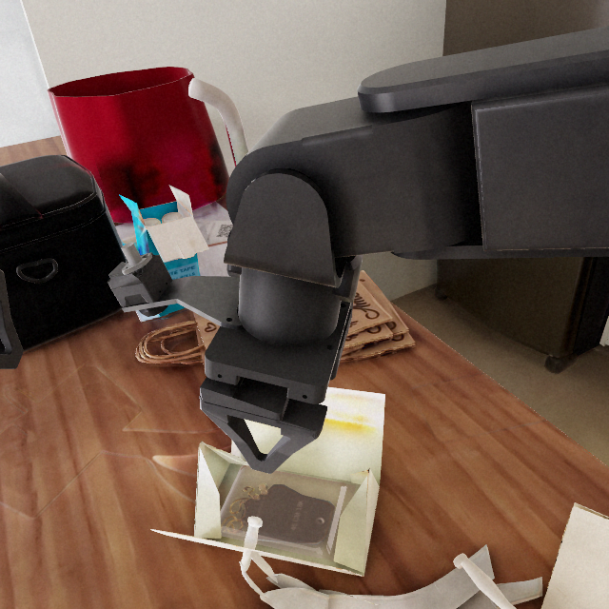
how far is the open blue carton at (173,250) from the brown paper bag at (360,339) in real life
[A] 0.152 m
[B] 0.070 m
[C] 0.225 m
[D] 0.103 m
[C]

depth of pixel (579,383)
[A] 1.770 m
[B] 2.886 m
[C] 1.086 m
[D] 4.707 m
[A]

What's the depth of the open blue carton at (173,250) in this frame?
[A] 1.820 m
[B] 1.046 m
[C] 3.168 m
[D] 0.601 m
[D]

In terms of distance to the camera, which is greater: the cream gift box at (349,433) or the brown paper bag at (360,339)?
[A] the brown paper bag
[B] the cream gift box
[A]

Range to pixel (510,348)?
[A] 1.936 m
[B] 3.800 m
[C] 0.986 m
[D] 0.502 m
[A]

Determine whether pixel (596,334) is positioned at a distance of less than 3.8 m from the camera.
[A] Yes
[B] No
[A]

